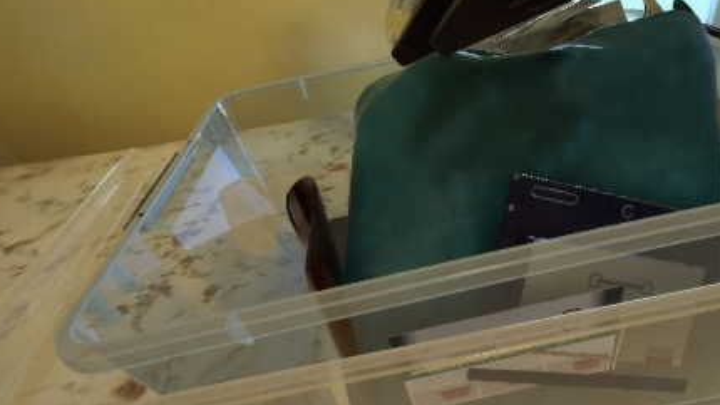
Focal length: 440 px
Question: Estimate the distance that separates the brown curled wrapper at (x=317, y=231) and the point at (x=246, y=39). In meters, please. Answer in JSON.
Answer: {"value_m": 1.034}

Question: Estimate the distance that separates the point at (x=365, y=97) and the point at (x=677, y=194). In meters, please. Answer in JSON.
Answer: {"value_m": 0.287}

Question: Estimate the distance that separates the point at (x=206, y=99) and the point at (x=719, y=136). In meters, please. Answer in JSON.
Answer: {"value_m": 1.246}

Question: Estimate the distance that separates the point at (x=506, y=134) and the point at (x=709, y=74). In meters, please. Answer in JSON.
Answer: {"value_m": 0.179}

Question: Taking 0.1 m as the threshold, is the brown curled wrapper at (x=317, y=231) beyond it from the camera? Answer in JSON.
Answer: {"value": true}

Question: Please tell me whether the point at (x=719, y=136) or the point at (x=206, y=99) is farther from the camera. Answer in JSON.
Answer: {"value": "point at (x=206, y=99)"}

Question: Which one is more distant from the lens: the point at (x=709, y=74) or the point at (x=365, y=97)? Answer in JSON.
Answer: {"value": "point at (x=365, y=97)"}

Question: So how far away from us is the point at (x=506, y=134) in this picture, in meters? Answer in JSON.
Answer: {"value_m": 0.309}

